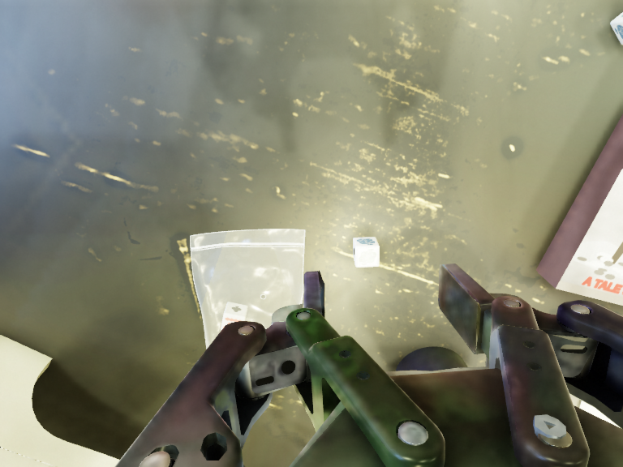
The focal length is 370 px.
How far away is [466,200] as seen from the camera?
24.9cm

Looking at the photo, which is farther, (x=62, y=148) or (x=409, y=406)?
(x=62, y=148)

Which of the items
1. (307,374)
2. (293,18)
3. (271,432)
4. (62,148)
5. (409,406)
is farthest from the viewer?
(271,432)

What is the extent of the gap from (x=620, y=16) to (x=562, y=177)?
91 millimetres

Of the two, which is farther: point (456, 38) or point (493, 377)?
point (456, 38)

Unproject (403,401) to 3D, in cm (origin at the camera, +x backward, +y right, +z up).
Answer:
(-7.7, 1.9, -3.5)

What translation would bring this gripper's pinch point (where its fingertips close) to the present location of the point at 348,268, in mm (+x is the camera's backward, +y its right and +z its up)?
(-98, -4, -2)

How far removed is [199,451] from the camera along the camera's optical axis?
2.87 inches

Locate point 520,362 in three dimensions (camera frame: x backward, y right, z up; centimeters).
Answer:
(-8.7, 4.9, -3.0)

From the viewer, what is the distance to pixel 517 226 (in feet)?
0.843

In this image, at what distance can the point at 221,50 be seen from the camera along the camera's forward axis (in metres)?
0.213

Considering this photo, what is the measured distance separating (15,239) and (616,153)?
0.394 metres

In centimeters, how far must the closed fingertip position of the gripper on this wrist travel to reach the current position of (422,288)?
11.8

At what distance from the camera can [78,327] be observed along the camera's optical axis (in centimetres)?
28.9

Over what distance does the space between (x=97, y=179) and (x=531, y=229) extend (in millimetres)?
293

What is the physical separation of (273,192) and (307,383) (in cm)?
14.7

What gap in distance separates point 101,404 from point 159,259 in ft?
0.519

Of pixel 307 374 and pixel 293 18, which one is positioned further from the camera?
pixel 293 18

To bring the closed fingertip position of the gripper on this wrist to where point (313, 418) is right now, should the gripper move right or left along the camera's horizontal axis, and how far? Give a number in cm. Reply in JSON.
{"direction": "left", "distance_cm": 3.0}

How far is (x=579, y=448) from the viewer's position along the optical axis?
0.065 meters

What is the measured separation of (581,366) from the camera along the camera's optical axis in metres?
0.114

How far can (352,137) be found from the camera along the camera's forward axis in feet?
0.763

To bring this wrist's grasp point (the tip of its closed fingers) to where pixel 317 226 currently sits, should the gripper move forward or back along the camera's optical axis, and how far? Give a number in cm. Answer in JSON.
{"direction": "forward", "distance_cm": 8.5}

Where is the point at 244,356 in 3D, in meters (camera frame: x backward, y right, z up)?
(-0.106, -0.019, -0.035)

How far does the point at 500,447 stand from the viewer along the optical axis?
0.238 ft

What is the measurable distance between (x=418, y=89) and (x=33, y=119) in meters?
0.233

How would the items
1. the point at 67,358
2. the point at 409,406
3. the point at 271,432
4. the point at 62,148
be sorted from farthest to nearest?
the point at 271,432
the point at 67,358
the point at 62,148
the point at 409,406
